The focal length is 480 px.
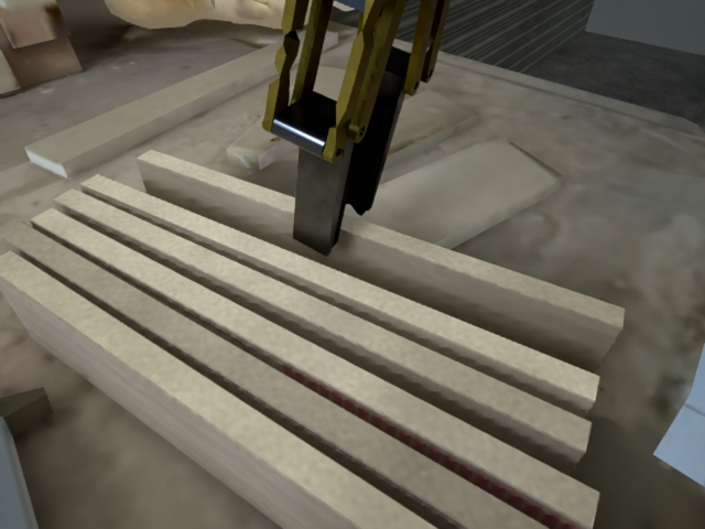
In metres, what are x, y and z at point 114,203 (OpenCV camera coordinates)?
(-0.138, -0.035, 0.279)

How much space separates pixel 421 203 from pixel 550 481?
227 mm

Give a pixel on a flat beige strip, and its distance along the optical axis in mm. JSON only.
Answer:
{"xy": [220, 440], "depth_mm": 178}

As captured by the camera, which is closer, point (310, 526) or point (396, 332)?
point (310, 526)

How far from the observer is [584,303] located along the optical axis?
222mm

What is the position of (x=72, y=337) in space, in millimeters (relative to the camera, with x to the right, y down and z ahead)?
(-126, 33, 217)

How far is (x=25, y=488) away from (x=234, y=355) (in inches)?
4.12

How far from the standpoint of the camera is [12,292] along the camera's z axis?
0.232 meters

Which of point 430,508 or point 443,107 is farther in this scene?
point 443,107

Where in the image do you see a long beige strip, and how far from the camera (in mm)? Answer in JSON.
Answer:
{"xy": [66, 162], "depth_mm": 389}

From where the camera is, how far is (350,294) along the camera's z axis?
223mm

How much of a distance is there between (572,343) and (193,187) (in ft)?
0.761

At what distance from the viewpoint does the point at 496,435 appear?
0.621ft

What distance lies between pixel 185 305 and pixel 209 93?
345 mm

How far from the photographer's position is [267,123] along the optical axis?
0.597ft

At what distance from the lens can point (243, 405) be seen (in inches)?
7.08

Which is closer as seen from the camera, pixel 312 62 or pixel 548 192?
pixel 312 62

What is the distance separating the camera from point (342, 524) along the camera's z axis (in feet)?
0.509

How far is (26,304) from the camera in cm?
23.0
